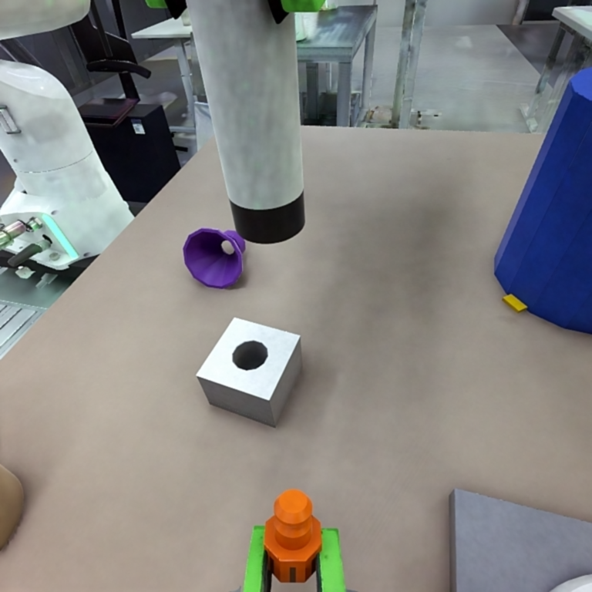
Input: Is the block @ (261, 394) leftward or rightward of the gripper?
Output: left
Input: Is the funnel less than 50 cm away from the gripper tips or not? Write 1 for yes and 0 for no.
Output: 1
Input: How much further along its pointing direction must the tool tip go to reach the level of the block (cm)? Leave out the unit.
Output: 9.6
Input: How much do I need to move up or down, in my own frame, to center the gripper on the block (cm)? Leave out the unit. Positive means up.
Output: 3.4
